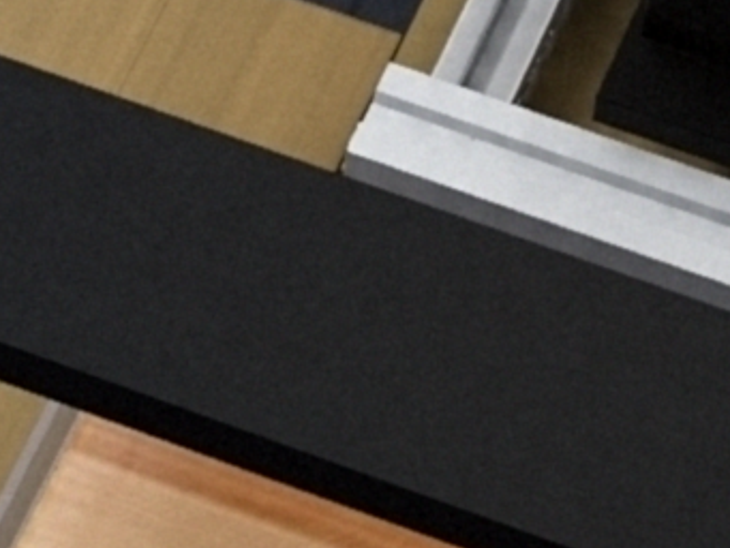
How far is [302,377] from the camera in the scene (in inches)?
31.77

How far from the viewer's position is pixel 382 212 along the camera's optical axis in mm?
827

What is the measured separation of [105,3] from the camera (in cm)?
148.1

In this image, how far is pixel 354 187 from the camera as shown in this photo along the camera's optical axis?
83.0cm

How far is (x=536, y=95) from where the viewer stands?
1464 millimetres

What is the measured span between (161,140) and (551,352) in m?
0.08

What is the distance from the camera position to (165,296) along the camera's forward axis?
815 mm

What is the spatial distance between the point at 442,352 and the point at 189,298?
0.04m

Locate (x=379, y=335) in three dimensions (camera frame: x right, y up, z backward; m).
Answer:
(0.002, -0.010, -0.813)

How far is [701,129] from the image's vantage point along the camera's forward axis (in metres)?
1.38

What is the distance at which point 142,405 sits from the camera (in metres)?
0.81

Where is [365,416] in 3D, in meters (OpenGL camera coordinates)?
(0.000, -0.023, -0.803)

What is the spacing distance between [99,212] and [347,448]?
0.202 ft

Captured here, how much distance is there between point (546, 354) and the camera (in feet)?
2.67

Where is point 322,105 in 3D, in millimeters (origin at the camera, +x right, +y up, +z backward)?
(-13, 50, -1464)
